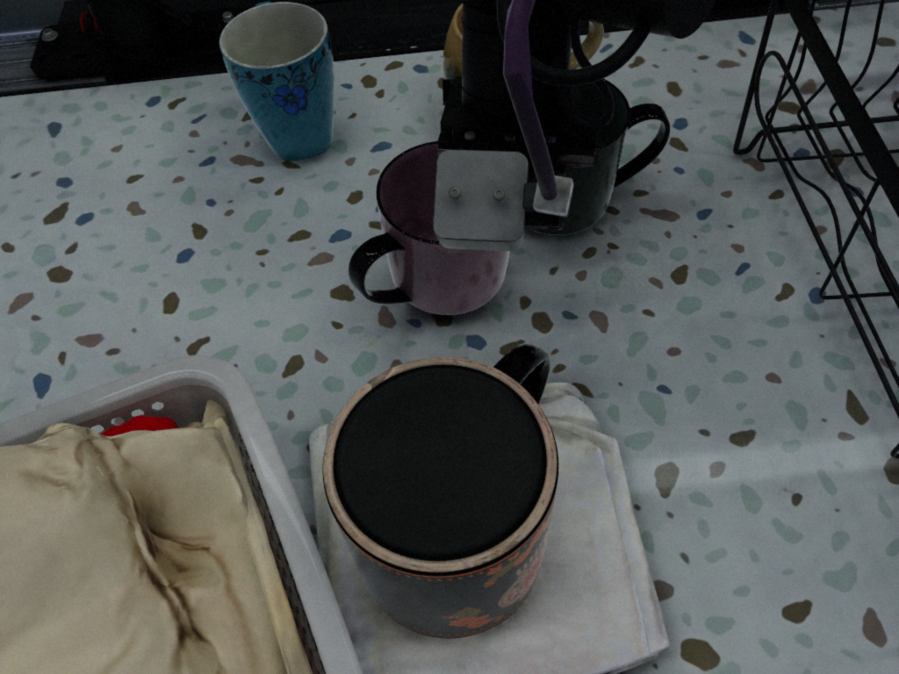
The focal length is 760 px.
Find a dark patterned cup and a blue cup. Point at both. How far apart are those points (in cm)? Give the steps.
Dark patterned cup: pixel (439, 493), depth ~ 32.2 cm
Blue cup: pixel (266, 61), depth ~ 62.5 cm
Difference across the image ~ 32.7 cm
Depth difference = 62.5 - 32.2 = 30.3 cm
Straight-line distance = sqrt(difference across the image**2 + depth difference**2) = sqrt(32.7**2 + 30.3**2) = 44.6 cm
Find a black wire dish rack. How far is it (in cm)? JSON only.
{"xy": [809, 31], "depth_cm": 46.7}
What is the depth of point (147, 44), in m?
0.704
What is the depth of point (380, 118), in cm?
66.9
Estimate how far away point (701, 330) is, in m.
0.531
